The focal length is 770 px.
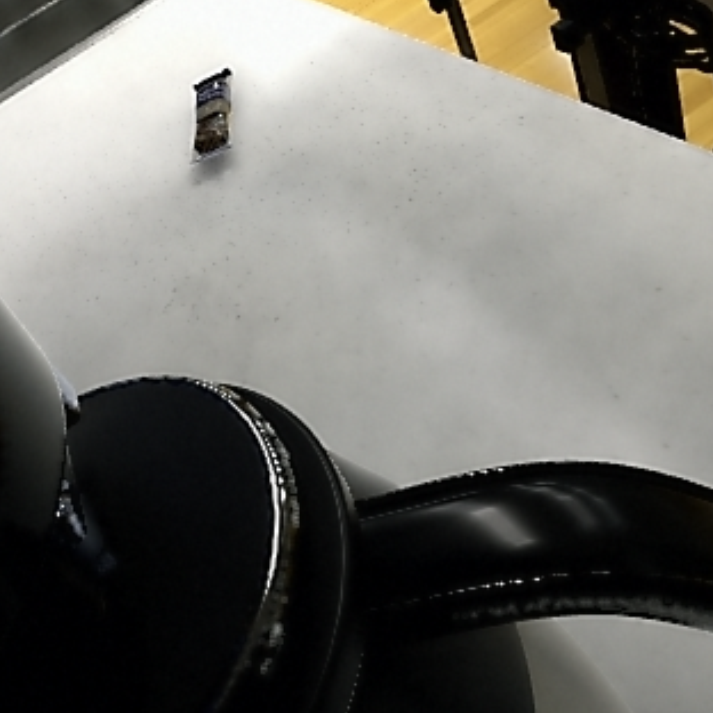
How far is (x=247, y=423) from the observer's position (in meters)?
0.127

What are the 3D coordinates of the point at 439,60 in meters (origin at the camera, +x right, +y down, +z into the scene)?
(0.067, -0.243, 0.612)

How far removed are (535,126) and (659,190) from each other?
0.109 meters

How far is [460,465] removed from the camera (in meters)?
0.363

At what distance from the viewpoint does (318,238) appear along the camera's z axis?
0.514 meters

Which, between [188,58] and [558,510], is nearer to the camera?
[558,510]

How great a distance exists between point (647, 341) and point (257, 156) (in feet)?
1.207

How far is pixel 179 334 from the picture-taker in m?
0.502

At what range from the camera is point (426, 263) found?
18.07 inches

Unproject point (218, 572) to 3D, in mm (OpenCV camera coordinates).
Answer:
(-20, 30, 111)

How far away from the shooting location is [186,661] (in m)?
0.104

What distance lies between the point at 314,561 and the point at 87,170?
70.2cm

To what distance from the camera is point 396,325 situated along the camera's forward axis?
435 mm

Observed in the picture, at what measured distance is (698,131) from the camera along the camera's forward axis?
1749mm

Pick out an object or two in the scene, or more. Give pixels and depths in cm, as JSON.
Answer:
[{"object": "snack bar", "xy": [215, 129], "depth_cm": 64.4}]

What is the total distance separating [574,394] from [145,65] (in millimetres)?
719
